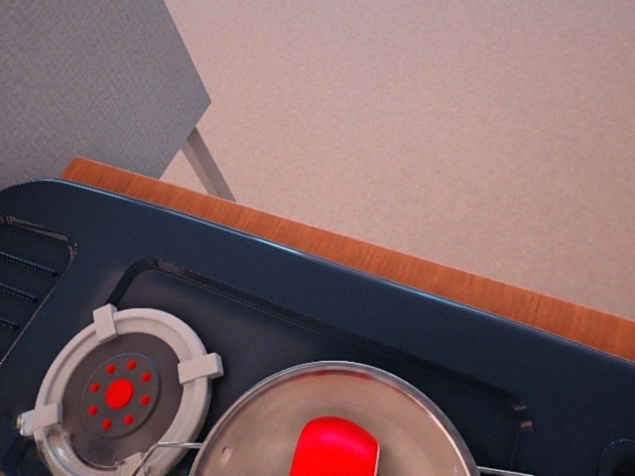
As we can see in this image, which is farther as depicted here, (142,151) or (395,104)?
(395,104)

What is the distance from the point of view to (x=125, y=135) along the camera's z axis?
0.424 m

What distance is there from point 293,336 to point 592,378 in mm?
122

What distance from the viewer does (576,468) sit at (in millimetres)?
181

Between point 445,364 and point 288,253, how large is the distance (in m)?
0.090

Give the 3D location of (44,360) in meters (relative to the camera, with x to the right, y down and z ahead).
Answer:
(-0.131, 0.059, 0.238)

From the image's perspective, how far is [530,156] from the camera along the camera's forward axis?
115.9cm

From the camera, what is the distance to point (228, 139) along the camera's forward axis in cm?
134.5

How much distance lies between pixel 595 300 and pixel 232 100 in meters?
1.032

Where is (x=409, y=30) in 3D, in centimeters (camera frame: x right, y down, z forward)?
(26.3, -59.7, 144.1)

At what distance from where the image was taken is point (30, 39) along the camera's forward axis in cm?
32.4

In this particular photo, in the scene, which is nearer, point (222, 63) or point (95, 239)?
point (95, 239)

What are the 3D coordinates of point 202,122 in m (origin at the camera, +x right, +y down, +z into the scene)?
(-0.321, -0.323, 1.394)

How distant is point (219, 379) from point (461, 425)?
0.104m

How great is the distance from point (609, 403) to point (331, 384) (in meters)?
0.105

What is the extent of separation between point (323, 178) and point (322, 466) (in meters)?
1.084

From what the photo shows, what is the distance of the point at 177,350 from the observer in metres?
0.228

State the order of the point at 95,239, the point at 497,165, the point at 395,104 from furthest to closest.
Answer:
the point at 395,104, the point at 497,165, the point at 95,239

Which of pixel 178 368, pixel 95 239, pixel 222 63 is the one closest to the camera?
pixel 178 368

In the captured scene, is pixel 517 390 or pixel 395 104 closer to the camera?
pixel 517 390

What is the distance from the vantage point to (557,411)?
19.1 centimetres

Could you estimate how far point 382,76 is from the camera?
1.366 meters

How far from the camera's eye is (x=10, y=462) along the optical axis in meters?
0.218
